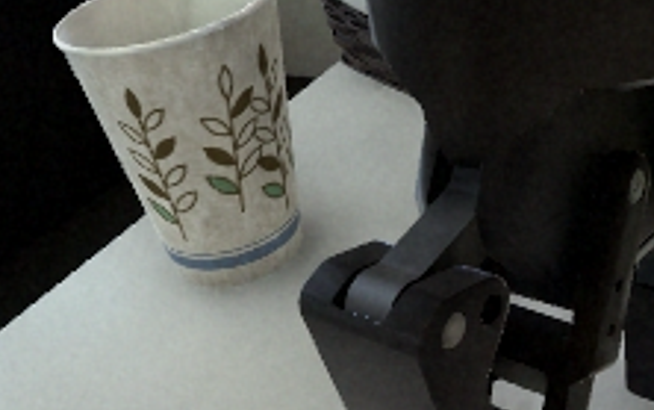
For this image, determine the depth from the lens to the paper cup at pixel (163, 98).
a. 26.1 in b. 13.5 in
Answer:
b
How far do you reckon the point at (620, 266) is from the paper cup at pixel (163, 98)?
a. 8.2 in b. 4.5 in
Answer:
a
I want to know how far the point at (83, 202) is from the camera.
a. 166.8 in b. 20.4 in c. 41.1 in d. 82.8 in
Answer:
c
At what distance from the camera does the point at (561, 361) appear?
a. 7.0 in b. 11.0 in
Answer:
a
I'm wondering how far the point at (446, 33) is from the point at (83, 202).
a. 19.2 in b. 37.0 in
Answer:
b
